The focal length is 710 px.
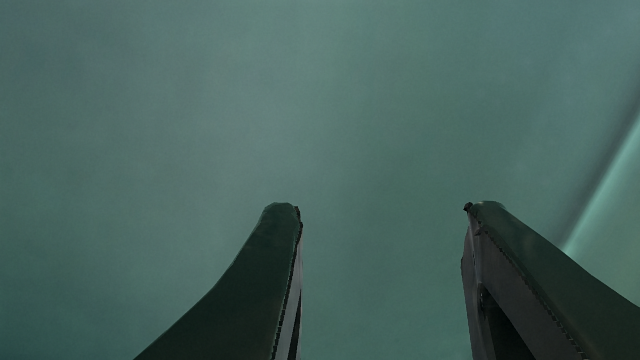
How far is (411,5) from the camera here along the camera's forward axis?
0.162 meters

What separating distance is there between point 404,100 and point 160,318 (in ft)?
0.340

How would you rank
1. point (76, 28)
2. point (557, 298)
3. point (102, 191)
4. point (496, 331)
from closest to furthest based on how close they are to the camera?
point (557, 298), point (496, 331), point (76, 28), point (102, 191)

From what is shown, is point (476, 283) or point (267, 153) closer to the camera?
point (476, 283)

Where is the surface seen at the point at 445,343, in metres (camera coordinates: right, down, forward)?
(0.040, 0.052, 0.224)

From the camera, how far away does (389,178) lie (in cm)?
18.9

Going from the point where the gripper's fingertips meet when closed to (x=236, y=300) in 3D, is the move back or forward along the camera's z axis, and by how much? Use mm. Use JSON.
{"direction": "back", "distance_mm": 39}

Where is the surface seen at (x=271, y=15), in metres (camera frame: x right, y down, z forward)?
(-0.011, -0.038, 0.164)

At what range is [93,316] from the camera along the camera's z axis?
0.219 metres

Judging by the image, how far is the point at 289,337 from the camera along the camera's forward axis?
3.26 inches

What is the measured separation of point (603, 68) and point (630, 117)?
0.054 feet

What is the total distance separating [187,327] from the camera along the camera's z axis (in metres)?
0.071

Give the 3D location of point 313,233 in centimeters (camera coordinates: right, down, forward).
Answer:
(-0.2, 1.5, 20.0)

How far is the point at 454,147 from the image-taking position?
18.4 centimetres

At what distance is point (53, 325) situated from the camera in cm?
22.2

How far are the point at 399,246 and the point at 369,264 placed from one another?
0.42 inches

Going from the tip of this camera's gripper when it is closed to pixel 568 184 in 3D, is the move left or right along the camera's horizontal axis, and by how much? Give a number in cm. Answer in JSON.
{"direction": "right", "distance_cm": 5.6}

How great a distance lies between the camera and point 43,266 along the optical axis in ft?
0.683

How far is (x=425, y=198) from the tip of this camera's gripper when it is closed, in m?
0.079

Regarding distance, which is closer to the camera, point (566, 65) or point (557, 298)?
point (557, 298)

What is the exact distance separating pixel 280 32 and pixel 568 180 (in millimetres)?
86

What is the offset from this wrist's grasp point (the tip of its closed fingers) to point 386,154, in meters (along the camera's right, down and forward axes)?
(0.007, -0.015, 0.069)

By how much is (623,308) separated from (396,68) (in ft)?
0.344

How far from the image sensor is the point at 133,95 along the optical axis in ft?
0.577

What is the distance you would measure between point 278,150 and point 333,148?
14 millimetres

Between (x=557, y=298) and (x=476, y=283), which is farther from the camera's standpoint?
(x=476, y=283)

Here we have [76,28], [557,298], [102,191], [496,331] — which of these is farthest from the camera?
[102,191]
